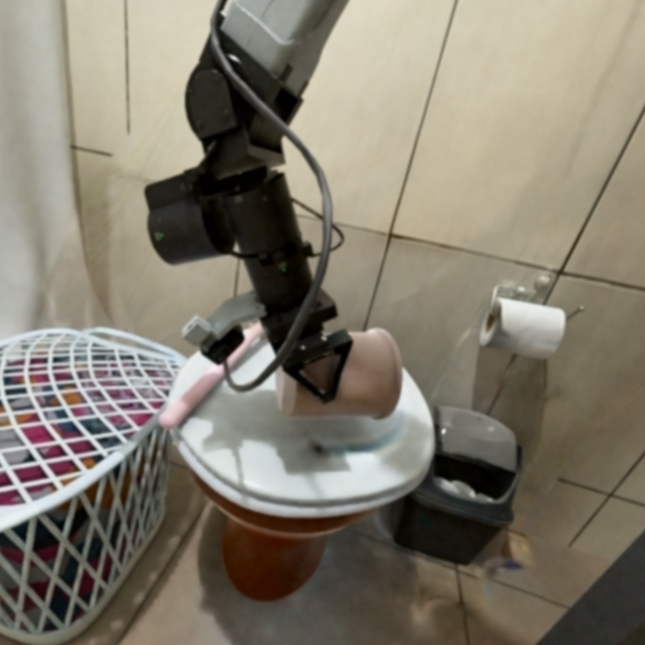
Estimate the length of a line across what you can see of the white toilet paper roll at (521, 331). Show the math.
Physical size ≈ 9.0 cm
Edge pixels: (517, 353), (527, 303)
Size in the image = √((527 - 517)² + (353 - 303)²) = 51 px
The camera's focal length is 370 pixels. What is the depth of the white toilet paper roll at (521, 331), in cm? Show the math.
Depth = focal length · physical size / size in the image = 370 · 9.0 / 51 = 65.3 cm
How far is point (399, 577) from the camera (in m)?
0.76
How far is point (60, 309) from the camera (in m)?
0.87
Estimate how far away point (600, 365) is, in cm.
72.4
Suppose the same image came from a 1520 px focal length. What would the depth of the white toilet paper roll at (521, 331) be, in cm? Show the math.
Depth = focal length · physical size / size in the image = 1520 · 9.0 / 51 = 268.2 cm
